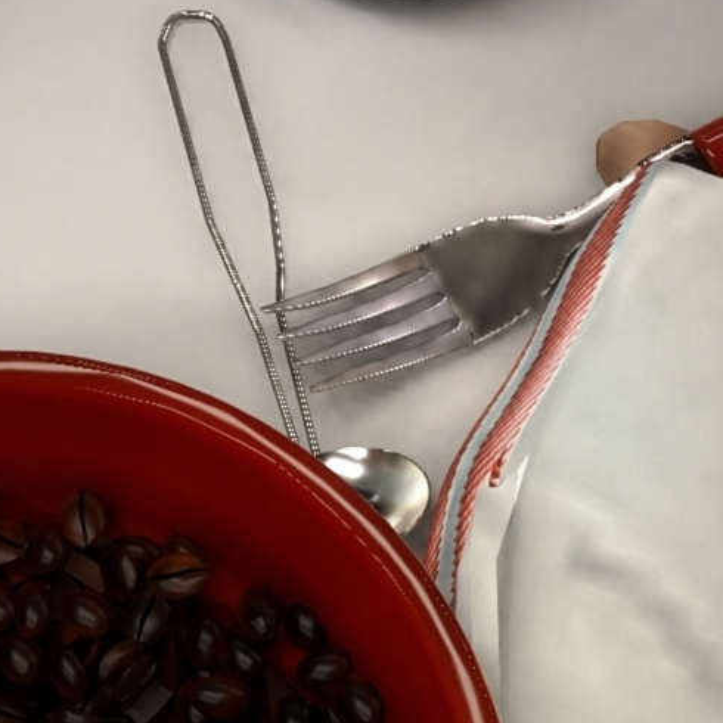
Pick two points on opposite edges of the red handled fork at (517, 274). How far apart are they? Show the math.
True size ≈ 2.1 cm
Endpoints: (493, 216), (531, 308)
Size in pixels = √((531 − 493)² + (308 − 216)²) = 100 px
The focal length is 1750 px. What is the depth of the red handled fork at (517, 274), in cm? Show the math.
Distance from the camera = focal length × true size / size in pixels = 1750 × 2.1 / 100 = 36.8 cm
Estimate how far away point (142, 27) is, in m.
0.378
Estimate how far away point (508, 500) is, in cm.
31.0
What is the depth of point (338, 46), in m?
0.381
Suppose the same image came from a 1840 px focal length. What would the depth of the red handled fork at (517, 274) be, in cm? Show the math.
Distance from the camera = focal length × true size / size in pixels = 1840 × 2.1 / 100 = 38.6 cm
